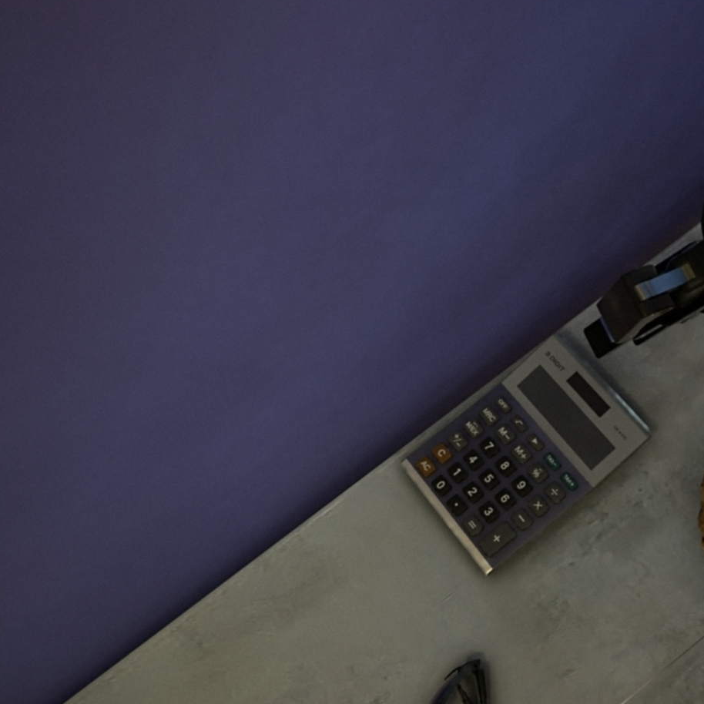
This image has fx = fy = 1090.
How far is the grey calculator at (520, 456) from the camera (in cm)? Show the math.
True size ~ 14.1 cm
Edges: (444, 520), (607, 383)
Apparent size = sqrt((607 - 444)**2 + (520 - 383)**2) = 213 px
Distance = focal length * true size / apparent size = 1090 * 14.1 / 213 = 72.2 cm
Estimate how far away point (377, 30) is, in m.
0.484
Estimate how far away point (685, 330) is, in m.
0.762
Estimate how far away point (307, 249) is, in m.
0.567
